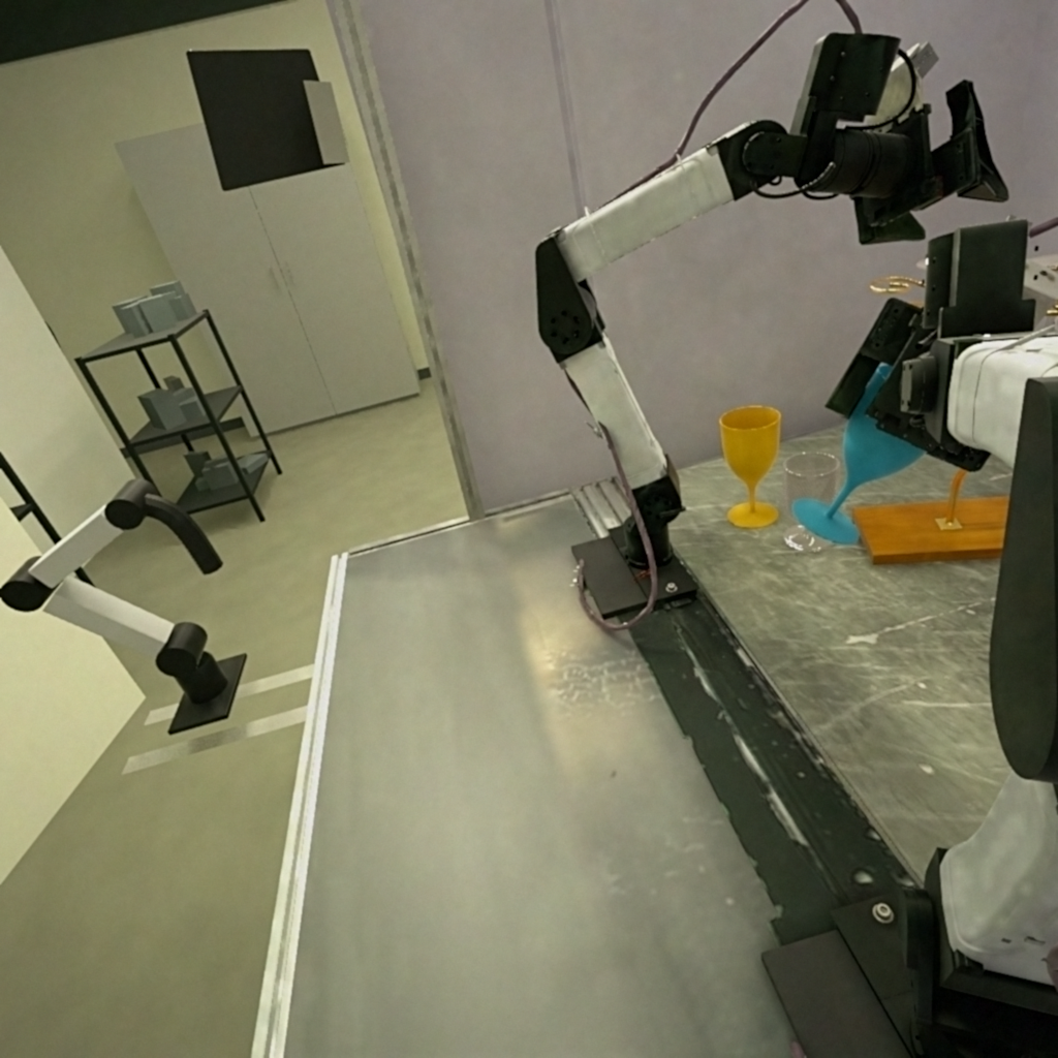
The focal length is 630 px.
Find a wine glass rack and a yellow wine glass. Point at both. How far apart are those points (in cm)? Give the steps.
Wine glass rack: at (968, 519), depth ≈ 84.8 cm
Yellow wine glass: at (738, 433), depth ≈ 88.6 cm
Gap across the image ≈ 32.1 cm
Depth gap = 88.6 - 84.8 = 3.8 cm
Distance = √(gap across the image² + depth gap²) = √(32.1² + 3.8²) = 32.3 cm
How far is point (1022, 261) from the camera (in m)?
0.390
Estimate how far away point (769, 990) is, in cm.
46.3
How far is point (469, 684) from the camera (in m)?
0.798
